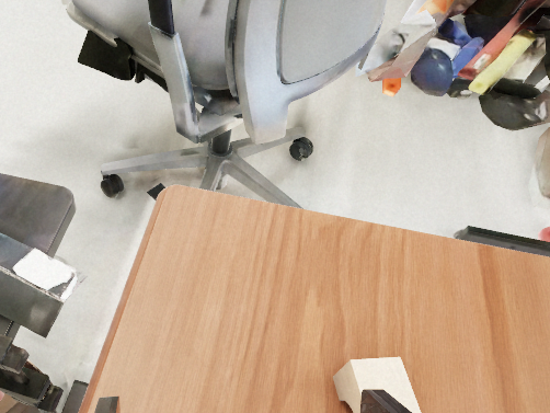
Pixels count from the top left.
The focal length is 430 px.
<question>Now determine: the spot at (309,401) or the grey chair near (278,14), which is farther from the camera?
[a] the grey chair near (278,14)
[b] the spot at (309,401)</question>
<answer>a</answer>
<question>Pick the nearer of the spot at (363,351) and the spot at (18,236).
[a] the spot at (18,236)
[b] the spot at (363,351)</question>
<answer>b</answer>
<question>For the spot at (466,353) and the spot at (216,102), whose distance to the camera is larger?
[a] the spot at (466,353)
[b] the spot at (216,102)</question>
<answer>b</answer>
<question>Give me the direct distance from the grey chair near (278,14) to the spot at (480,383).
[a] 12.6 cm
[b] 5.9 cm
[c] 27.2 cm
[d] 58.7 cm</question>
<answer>d</answer>
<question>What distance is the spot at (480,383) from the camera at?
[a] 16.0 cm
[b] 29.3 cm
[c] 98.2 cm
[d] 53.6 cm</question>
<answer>b</answer>
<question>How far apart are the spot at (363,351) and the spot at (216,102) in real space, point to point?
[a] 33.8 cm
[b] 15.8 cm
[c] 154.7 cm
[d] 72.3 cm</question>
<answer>d</answer>
